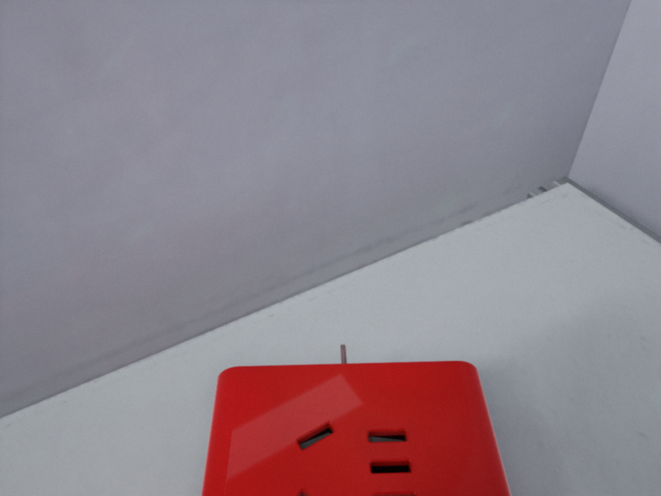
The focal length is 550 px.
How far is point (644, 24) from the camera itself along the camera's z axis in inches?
9.62

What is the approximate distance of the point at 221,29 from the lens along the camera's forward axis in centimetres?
15.5

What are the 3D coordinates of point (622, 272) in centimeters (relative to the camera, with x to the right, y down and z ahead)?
(12.1, 1.0, 22.8)

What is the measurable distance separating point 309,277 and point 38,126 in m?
0.126

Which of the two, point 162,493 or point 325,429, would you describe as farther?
point 162,493

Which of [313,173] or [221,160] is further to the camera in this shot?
[313,173]

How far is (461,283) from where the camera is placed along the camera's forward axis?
0.223 meters

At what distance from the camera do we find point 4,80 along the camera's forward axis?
134mm

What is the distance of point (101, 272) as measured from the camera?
182mm

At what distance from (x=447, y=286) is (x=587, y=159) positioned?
0.132 meters

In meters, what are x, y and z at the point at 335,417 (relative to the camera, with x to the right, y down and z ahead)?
(0.001, 0.035, 0.113)

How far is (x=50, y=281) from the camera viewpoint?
17.3 centimetres

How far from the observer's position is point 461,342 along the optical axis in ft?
0.660

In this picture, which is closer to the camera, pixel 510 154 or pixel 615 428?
pixel 615 428

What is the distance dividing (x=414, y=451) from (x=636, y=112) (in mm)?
226

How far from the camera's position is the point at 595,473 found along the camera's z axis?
165 mm

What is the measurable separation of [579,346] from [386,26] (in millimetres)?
132

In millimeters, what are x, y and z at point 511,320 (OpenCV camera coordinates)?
(69, 28, 209)

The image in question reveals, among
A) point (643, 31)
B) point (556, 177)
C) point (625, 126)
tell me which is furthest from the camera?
point (556, 177)

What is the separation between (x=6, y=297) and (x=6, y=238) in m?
0.022

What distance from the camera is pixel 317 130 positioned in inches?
7.69

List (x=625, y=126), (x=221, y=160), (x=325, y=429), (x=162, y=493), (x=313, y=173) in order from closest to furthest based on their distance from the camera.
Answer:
(x=325, y=429) < (x=162, y=493) < (x=221, y=160) < (x=313, y=173) < (x=625, y=126)

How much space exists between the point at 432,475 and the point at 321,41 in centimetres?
13.1
